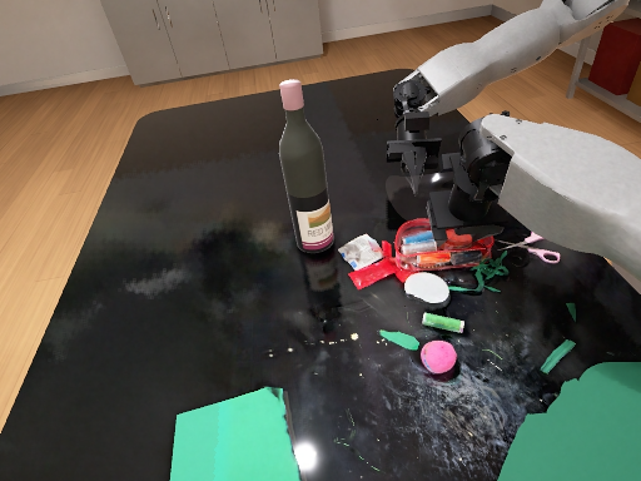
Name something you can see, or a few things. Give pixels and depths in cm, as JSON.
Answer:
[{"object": "white round disc", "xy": [420, 283], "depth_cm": 65.5}, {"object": "white printed sachet", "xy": [366, 256], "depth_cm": 71.9}, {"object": "dark wine bottle", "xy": [316, 209], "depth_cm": 68.1}, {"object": "pink handled scissors", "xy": [540, 253], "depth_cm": 67.6}, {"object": "green thread spool", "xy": [446, 325], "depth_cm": 58.3}]

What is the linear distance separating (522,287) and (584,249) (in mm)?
191

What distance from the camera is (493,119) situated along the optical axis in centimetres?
47.9

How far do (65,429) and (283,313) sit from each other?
0.325 m

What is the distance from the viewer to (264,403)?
532 millimetres

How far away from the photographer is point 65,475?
501mm

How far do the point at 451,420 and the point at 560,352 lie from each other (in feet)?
0.585

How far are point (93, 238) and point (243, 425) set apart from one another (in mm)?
558

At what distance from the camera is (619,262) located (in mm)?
428

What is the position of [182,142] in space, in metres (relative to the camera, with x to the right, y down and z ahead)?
(-0.383, -0.272, 1.146)

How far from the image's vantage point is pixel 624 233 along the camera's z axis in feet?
1.327

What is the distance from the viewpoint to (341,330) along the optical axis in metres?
0.615

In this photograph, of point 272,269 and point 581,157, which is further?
point 272,269

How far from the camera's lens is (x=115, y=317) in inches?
26.93

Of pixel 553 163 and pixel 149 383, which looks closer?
pixel 553 163

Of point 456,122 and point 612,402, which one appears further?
point 456,122

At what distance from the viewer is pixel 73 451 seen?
52.2 cm

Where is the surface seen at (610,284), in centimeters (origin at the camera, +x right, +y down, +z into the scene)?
(43.5, 6.7, 62.2)
